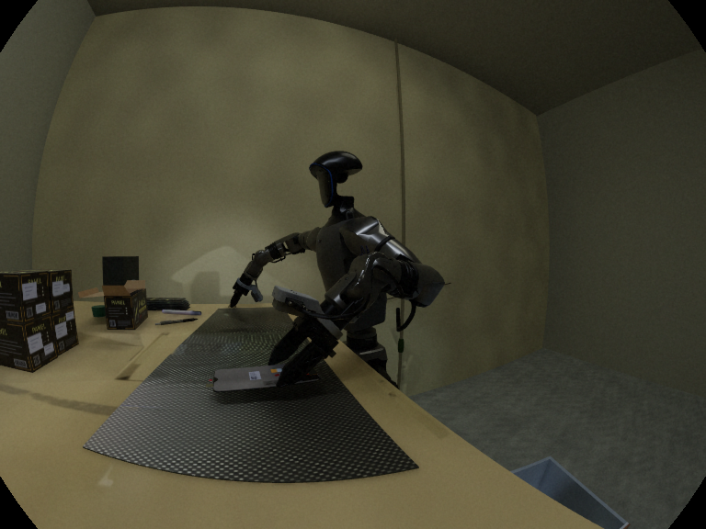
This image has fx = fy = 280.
For this image, determine the depth of the spot at pixel (156, 411).
Options: 1777 mm | 269 mm | 947 mm | 505 mm
269 mm
Estimate the camera's range to the open carton box near (134, 312).
Options: 279 mm | 612 mm
612 mm
Looking at this photo, is the spot at pixel (217, 437) or the spot at pixel (158, 368) farther from where the picture was taken?
Options: the spot at pixel (158, 368) | the spot at pixel (217, 437)
the spot at pixel (158, 368)
